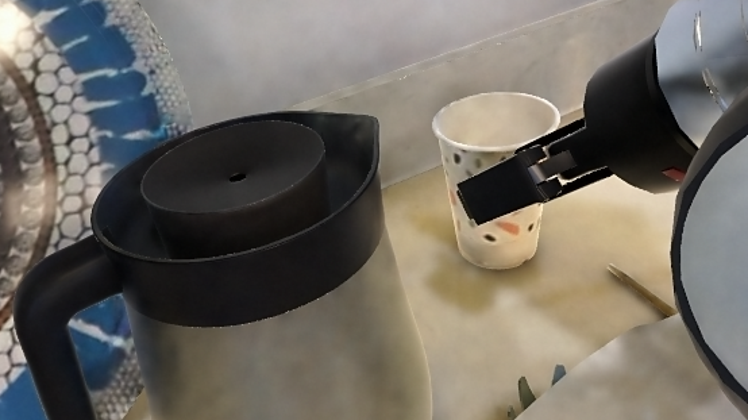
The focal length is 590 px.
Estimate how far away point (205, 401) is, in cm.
25.1
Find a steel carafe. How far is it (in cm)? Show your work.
Pixel: (280, 336)
Edges: (32, 380), (408, 303)
Apparent span = √((408 − 32)² + (380 − 303)²) = 384 px
Real span ≈ 16.7 cm
Distance from the camera = focal length × real span / apparent span = 590 × 16.7 / 384 = 25.7 cm
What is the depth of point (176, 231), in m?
0.248
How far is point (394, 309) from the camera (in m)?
0.277
